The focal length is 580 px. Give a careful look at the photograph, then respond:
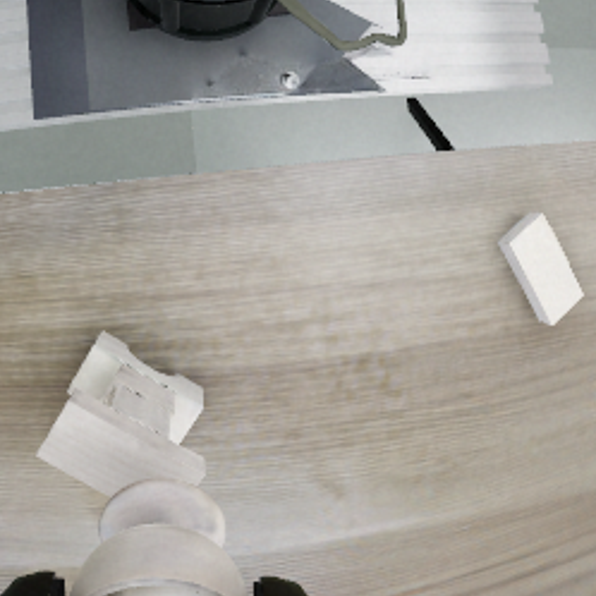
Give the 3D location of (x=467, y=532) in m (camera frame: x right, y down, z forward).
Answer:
(0.120, 0.161, 0.372)

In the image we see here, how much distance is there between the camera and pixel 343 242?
31.5 cm

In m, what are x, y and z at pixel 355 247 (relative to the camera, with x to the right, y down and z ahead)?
(0.031, -0.027, 0.317)

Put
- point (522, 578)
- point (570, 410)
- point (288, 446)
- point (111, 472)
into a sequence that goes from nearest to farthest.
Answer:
point (111, 472)
point (288, 446)
point (570, 410)
point (522, 578)

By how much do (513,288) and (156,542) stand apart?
27.0cm

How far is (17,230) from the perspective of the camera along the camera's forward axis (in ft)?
0.918

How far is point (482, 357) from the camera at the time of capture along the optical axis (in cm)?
34.6

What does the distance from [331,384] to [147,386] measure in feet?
0.359

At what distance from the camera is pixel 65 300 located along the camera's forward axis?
0.292m

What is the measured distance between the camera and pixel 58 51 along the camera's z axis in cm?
25.6

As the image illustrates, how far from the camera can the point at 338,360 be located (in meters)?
0.327

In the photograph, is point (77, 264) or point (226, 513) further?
point (226, 513)

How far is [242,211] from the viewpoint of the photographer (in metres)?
0.301

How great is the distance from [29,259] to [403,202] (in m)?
0.205

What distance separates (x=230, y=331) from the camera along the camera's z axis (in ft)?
1.025

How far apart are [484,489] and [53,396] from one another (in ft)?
0.906

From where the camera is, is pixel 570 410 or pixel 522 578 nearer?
pixel 570 410
